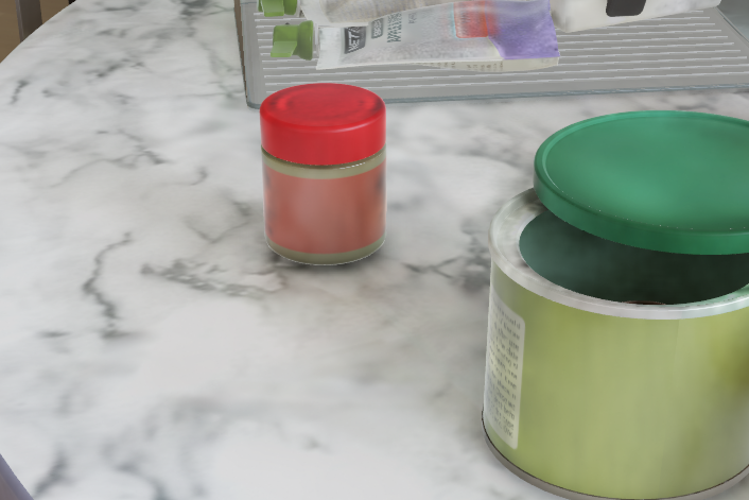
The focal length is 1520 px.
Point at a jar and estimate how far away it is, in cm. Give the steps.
Pixel: (294, 203)
Opposite edges: (263, 205), (386, 203)
Apparent size = sqrt((386 - 263)^2 + (205 - 203)^2) = 123 px
True size: about 4.3 cm
Distance = focal length * true size / apparent size = 1520 * 4.3 / 123 = 53.1 cm
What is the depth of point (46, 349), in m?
0.49
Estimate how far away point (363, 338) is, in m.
0.50
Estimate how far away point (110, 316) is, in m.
0.51
